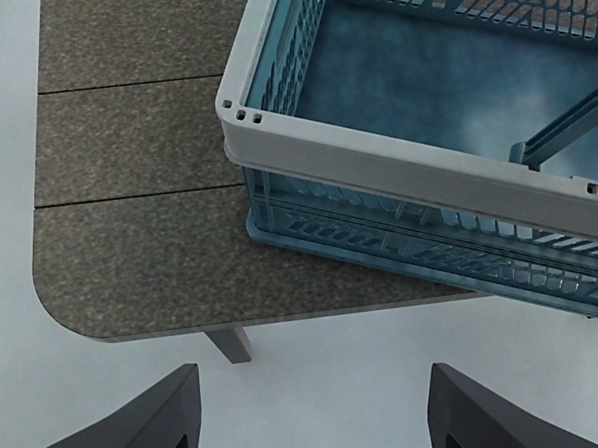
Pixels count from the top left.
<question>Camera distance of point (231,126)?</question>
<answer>227 mm</answer>
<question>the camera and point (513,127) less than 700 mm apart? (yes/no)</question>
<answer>Yes</answer>
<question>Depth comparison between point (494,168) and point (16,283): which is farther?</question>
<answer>Point (16,283)</answer>
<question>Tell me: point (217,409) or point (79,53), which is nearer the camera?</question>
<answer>Point (79,53)</answer>
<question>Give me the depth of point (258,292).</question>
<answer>355 mm</answer>
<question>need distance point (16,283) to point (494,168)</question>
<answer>1012 mm</answer>
